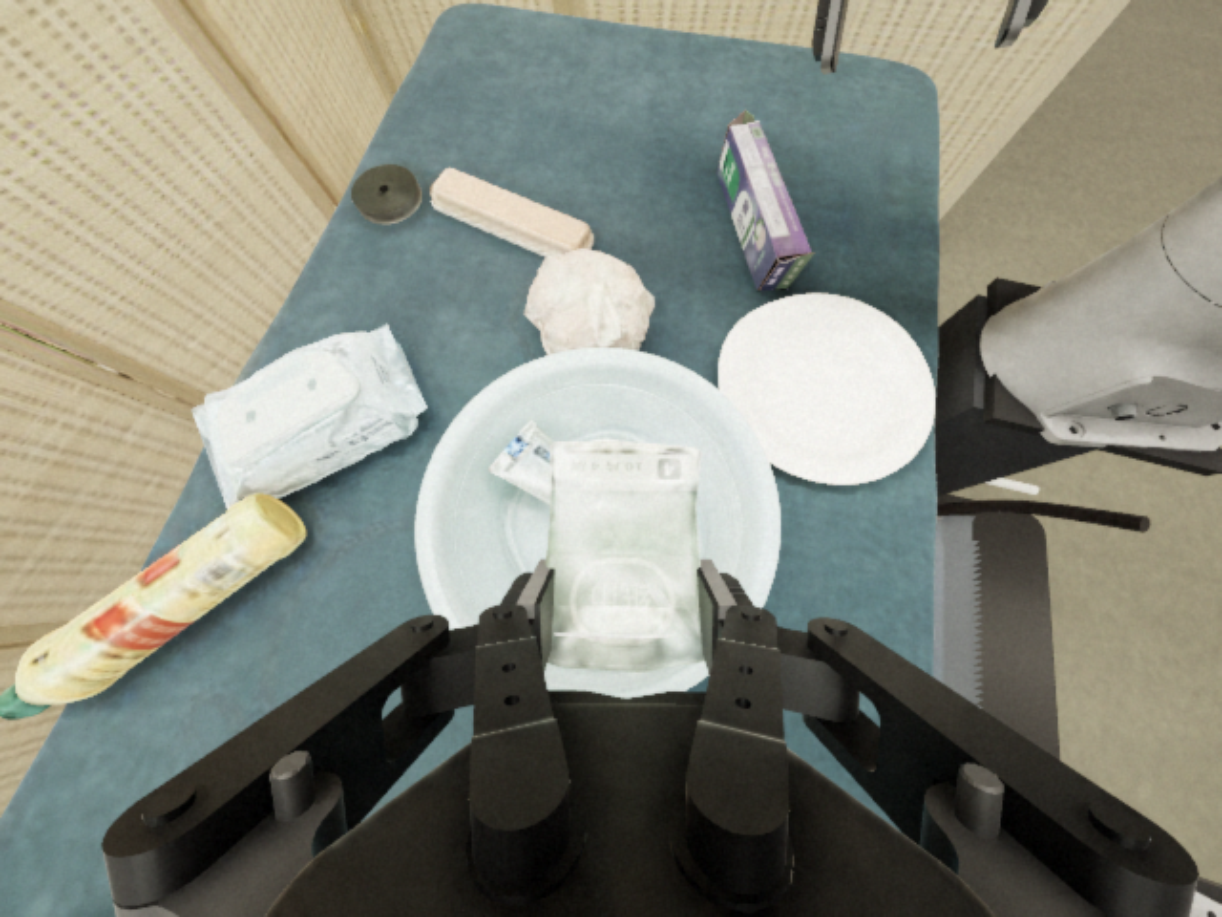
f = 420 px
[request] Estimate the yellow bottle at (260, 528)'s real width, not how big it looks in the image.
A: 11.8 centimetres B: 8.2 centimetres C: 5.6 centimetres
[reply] C
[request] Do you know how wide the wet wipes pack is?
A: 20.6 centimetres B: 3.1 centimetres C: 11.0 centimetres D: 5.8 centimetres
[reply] C
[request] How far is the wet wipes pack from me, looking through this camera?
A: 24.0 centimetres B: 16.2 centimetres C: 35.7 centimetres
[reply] C
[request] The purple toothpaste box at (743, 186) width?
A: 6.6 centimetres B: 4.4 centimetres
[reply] A
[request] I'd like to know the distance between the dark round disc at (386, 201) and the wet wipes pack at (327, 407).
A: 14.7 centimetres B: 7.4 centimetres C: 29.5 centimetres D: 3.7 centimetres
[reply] C
